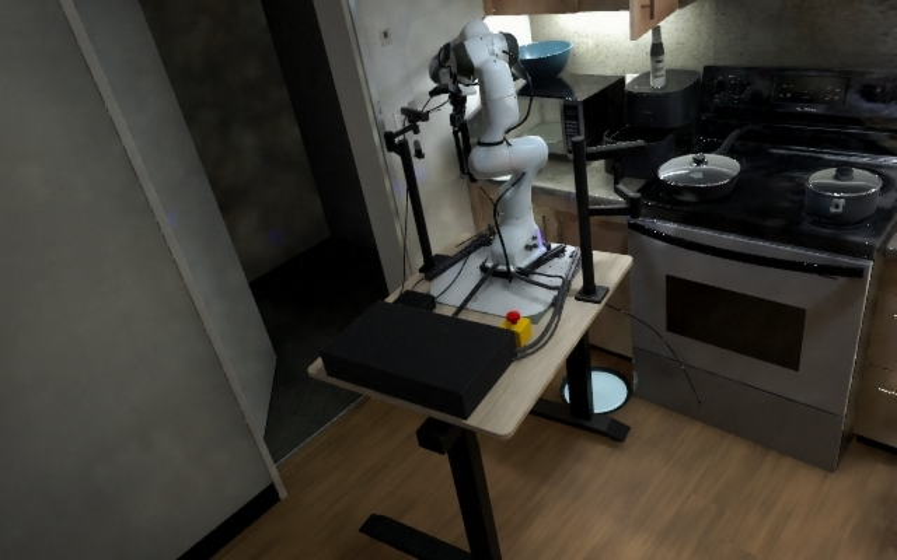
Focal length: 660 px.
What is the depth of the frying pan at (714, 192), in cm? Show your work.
Actual size: about 21.1 cm
Edges: (664, 189), (732, 188)
Size in pixels = sqrt((732 - 664)^2 + (189 - 188)^2) = 68 px
Depth = focal length * actual size / size in pixels = 660 * 21.1 / 68 = 204.8 cm
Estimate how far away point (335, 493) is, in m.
2.583
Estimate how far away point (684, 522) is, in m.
2.203
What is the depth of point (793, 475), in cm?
228.7
